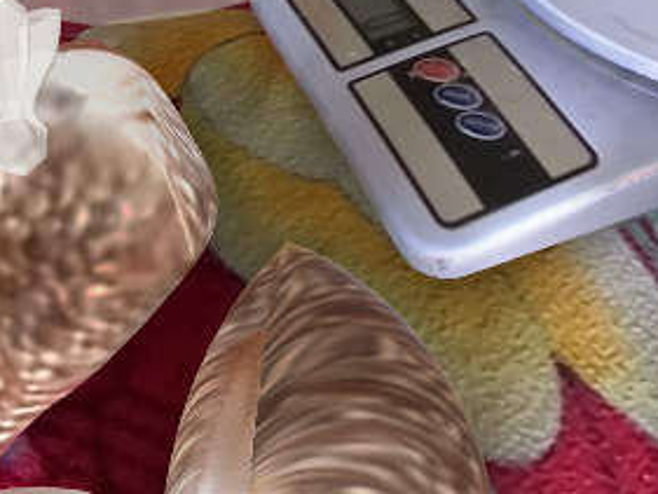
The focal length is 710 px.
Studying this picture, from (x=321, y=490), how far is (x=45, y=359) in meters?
0.08

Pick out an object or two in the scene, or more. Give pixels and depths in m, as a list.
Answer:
- white digital kitchen scale (453, 134): 0.213 m

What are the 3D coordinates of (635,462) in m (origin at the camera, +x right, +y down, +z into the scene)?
(0.085, 0.056, 0.175)

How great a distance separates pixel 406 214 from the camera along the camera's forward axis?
0.20 meters

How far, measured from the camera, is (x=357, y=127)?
221mm

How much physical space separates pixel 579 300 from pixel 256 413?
0.389ft

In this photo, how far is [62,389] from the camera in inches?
6.70

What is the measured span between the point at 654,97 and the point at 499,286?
8.5cm

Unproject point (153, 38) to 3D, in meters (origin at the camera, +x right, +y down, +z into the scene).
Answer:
(-0.068, -0.085, 0.269)

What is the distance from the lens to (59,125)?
15.8cm

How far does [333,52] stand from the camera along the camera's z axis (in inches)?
9.55

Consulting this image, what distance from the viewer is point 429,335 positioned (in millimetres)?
204

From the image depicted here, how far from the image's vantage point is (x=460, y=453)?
13.4cm

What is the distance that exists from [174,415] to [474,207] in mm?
103

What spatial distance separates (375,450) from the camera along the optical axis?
0.406 ft
